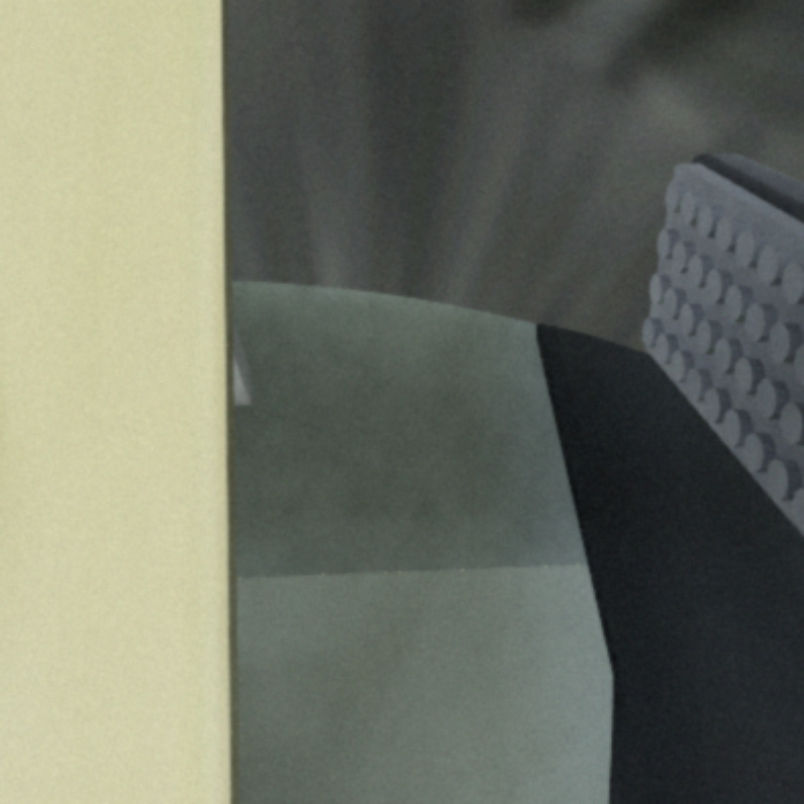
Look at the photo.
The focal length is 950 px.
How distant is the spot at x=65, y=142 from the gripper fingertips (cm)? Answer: 32.3 cm
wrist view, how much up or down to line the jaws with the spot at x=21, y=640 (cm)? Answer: down: 20.6 cm
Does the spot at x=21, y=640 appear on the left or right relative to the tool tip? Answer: left
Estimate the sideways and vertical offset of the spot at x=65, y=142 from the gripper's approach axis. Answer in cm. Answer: left: 9.9 cm, down: 5.5 cm
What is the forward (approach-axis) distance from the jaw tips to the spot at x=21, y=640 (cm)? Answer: 16.4 cm
